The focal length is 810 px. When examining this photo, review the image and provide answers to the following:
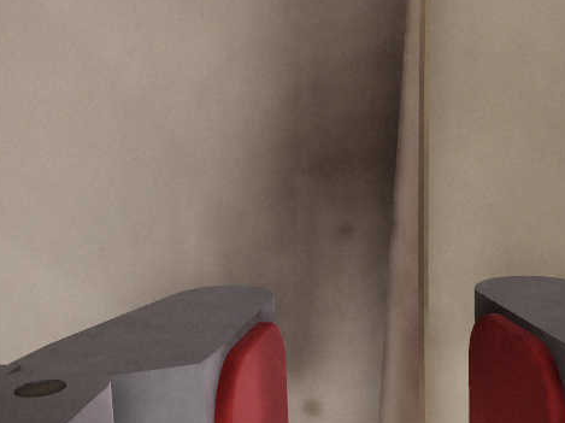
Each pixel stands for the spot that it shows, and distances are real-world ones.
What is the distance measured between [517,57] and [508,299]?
7.0 centimetres

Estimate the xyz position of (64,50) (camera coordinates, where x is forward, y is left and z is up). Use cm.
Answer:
(17.0, 4.5, 3.3)

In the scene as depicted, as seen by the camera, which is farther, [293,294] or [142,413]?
[293,294]

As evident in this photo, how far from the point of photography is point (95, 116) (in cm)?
17.2

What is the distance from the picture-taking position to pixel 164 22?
0.169 metres

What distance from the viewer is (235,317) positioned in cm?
12.9

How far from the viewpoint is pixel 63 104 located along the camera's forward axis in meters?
0.172

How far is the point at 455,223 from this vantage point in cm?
18.5

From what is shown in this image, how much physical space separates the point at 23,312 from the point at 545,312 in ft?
0.365

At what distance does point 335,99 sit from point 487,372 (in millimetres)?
68

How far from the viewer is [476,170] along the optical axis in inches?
7.20

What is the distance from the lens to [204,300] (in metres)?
0.140

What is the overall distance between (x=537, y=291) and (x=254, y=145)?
67 millimetres

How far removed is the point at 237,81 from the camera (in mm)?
170

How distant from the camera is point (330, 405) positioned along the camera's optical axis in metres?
0.180

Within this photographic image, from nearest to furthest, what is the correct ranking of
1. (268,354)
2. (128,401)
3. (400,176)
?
(128,401) < (268,354) < (400,176)

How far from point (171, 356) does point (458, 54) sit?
10.3 cm

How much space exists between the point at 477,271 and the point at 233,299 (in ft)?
0.232

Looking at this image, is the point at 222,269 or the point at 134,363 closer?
the point at 134,363

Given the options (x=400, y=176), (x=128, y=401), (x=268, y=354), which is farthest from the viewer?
(x=400, y=176)

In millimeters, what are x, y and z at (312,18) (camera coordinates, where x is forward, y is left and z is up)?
(168, -6, 40)

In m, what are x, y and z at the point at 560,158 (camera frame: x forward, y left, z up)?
(0.182, -0.063, 0.012)

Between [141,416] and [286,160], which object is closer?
[141,416]
